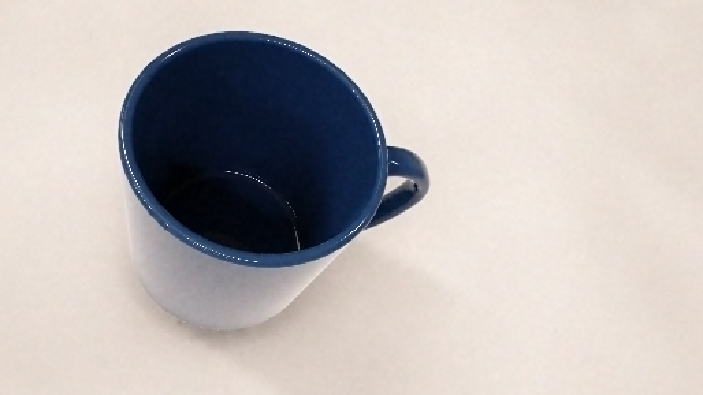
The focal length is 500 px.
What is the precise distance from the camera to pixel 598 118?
358 millimetres

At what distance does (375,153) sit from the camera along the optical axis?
0.161 meters

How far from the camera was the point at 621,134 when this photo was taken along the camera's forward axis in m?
0.359

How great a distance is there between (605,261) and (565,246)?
28 mm

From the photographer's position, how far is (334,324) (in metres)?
0.228

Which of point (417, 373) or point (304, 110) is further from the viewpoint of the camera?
point (417, 373)

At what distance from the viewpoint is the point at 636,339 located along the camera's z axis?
28.5 cm

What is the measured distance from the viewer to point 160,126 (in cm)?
17.2

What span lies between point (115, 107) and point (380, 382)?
0.585 feet

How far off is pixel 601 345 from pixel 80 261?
0.861ft

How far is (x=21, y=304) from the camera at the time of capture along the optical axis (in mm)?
189

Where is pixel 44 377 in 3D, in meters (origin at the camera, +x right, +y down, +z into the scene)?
(-0.113, 0.066, 0.182)

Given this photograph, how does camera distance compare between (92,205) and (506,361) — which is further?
(506,361)

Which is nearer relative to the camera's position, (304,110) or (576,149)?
(304,110)

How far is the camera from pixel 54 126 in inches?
8.73

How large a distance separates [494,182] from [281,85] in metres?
0.164

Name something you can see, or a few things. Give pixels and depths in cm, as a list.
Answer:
- mug (261, 192): 23.7 cm

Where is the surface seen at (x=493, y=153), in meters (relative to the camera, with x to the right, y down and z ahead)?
(0.087, -0.027, 0.308)
